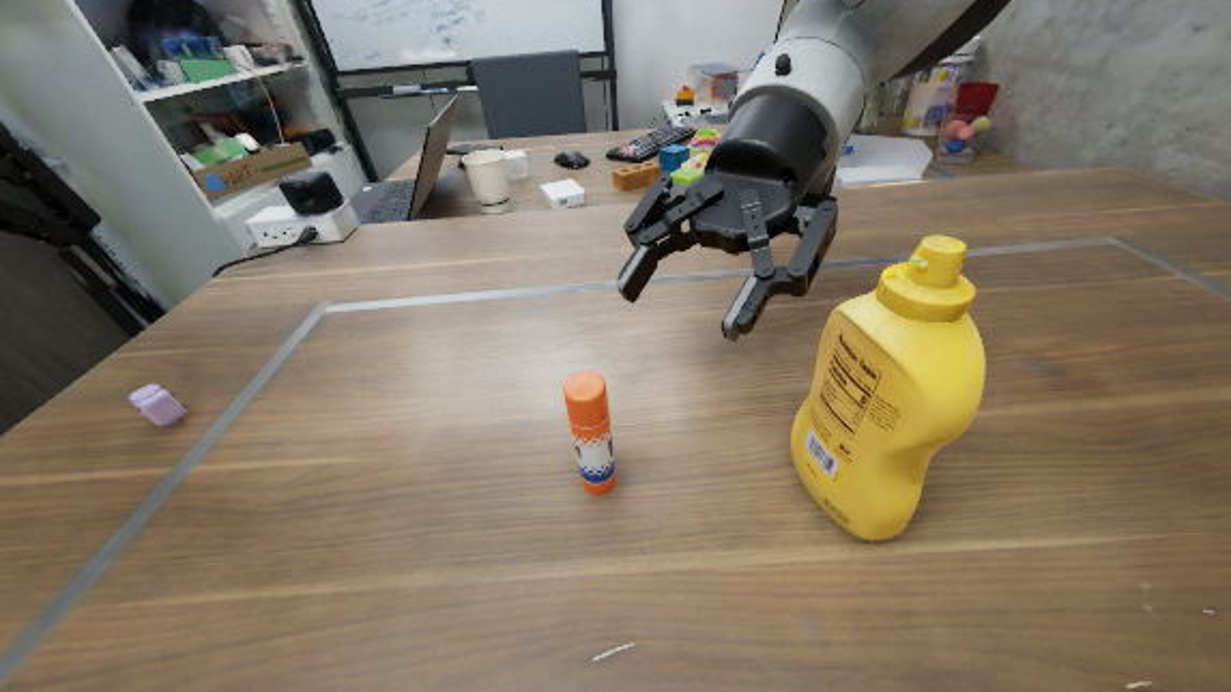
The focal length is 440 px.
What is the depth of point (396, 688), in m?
0.245
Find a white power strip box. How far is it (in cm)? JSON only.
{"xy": [344, 222], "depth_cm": 72.4}
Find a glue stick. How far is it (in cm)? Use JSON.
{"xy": [598, 476], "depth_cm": 31.2}
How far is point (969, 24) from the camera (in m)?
0.265
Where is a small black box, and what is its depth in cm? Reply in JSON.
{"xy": [316, 192], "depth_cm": 67.2}
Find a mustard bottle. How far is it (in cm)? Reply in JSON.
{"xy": [894, 428], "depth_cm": 23.2}
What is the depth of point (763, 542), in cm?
29.5
